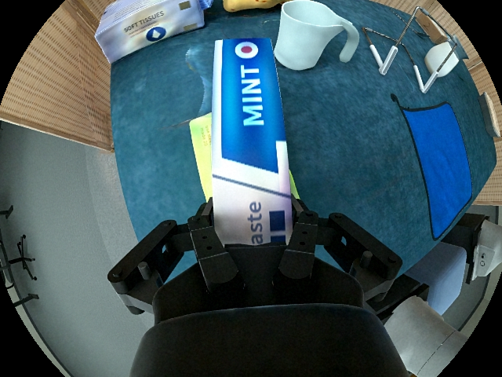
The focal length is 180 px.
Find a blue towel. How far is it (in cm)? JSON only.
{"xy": [455, 170], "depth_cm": 24.8}
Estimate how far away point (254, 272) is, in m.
0.068
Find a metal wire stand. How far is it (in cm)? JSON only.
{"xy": [427, 86], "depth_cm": 22.5}
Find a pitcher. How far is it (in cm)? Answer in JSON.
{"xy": [302, 23], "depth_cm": 14.7}
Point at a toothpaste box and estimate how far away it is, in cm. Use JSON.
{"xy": [239, 115], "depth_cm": 12.2}
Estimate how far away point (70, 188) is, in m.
0.989
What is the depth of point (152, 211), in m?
0.243
